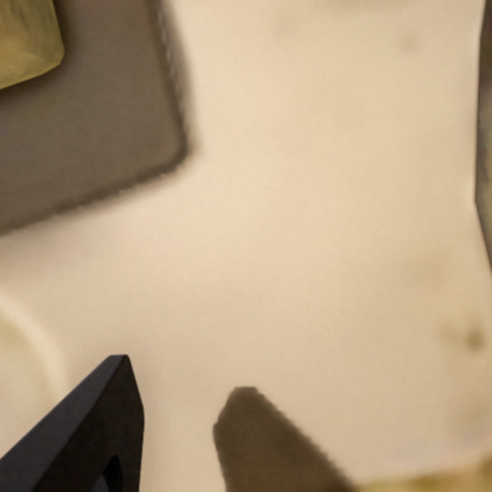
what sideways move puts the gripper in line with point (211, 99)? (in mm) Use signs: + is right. -20
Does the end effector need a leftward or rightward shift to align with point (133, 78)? left
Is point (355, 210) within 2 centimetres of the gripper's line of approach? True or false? true
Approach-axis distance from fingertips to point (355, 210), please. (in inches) 1.2
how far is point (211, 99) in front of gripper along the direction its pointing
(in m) 0.042
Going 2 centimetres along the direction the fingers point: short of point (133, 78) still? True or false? true
